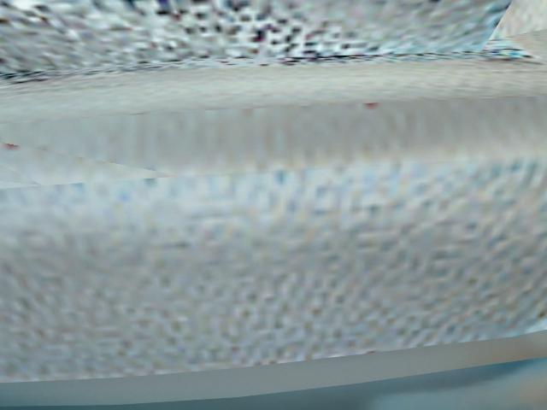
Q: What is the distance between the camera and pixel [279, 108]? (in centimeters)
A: It's 2.0 centimeters away.
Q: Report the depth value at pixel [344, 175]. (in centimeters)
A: Depth: 2.0 centimeters.
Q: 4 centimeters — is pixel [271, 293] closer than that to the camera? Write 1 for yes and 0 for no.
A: 1
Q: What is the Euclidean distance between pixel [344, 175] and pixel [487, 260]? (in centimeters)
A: roughly 1.0 centimeters
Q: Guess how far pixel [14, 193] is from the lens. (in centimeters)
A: Maybe 1.9 centimeters.
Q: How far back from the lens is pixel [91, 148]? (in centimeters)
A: About 2.0 centimeters.
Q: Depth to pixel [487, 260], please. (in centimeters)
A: It's about 2.4 centimeters away.
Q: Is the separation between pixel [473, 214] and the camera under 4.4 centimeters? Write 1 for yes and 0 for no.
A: 1
